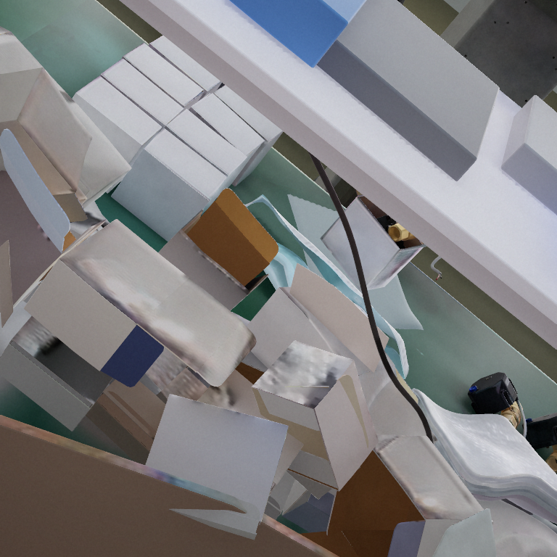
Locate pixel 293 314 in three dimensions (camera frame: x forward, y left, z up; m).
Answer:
(1.337, -0.018, -0.043)

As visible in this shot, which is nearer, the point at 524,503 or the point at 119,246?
the point at 119,246

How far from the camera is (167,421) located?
1.035 metres

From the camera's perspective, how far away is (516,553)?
53.06 inches

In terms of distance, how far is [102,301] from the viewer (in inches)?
43.43

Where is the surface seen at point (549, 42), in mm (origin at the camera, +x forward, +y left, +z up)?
(1912, -460, 401)

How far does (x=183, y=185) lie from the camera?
150.0 centimetres

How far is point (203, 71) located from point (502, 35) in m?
0.541

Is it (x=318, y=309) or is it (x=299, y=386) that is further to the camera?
(x=318, y=309)

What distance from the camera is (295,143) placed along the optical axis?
3695 mm

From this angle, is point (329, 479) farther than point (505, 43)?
No

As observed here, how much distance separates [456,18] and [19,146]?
1203 mm

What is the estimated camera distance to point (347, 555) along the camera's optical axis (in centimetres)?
121.4

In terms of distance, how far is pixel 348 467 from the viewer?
1.149 metres

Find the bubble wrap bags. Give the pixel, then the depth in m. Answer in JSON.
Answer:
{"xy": [492, 448], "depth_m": 1.557}

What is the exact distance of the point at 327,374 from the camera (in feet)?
3.709

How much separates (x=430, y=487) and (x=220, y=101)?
29.31 inches

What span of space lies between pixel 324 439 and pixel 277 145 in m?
2.574
